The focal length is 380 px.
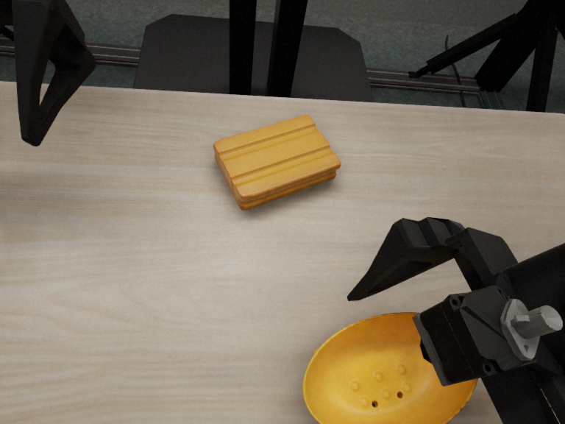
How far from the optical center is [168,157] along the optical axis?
1.234ft

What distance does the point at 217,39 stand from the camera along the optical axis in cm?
103.2

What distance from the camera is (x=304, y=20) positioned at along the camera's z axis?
1.548 m

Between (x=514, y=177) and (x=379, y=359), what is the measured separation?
27.7 centimetres

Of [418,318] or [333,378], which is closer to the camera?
[418,318]

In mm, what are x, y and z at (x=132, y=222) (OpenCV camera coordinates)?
(-134, 10, 337)

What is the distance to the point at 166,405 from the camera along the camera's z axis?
270 mm

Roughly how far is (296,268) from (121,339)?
0.493 ft

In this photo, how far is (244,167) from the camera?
34.7 centimetres

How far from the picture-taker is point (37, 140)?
231 millimetres

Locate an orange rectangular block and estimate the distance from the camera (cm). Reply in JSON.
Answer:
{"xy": [279, 150], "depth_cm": 36.2}

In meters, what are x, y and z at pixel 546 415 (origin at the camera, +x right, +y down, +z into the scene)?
(0.113, 0.087, 0.161)

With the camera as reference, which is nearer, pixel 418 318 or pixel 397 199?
pixel 418 318

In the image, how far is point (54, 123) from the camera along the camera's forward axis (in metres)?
0.380

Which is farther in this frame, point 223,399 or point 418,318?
point 223,399

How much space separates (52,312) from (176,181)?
0.492 feet

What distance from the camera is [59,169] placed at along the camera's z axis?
1.162ft

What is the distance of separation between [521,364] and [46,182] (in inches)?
14.86
